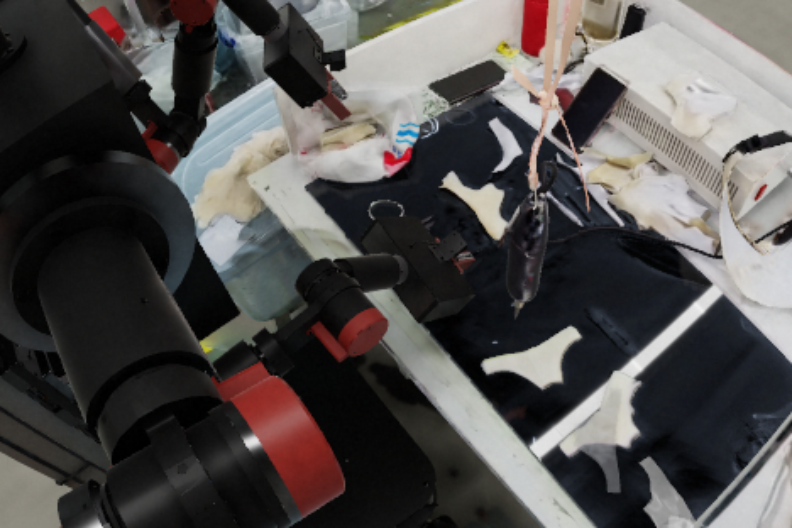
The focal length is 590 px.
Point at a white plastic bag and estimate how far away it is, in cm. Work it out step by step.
Pixel: (391, 127)
Opposite edges: (296, 144), (419, 128)
Size in the image = sqrt((419 - 296)^2 + (144 - 128)^2) = 124 px
Real size: about 21.5 cm
Distance from the camera = focal length * real size / size in the image = 590 * 21.5 / 124 = 102.3 cm
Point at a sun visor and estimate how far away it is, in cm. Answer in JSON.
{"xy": [774, 285], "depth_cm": 83.6}
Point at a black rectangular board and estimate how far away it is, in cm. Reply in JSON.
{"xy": [677, 315], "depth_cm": 81.7}
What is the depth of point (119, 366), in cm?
27.6
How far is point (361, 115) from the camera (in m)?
0.999
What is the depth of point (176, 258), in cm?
41.2
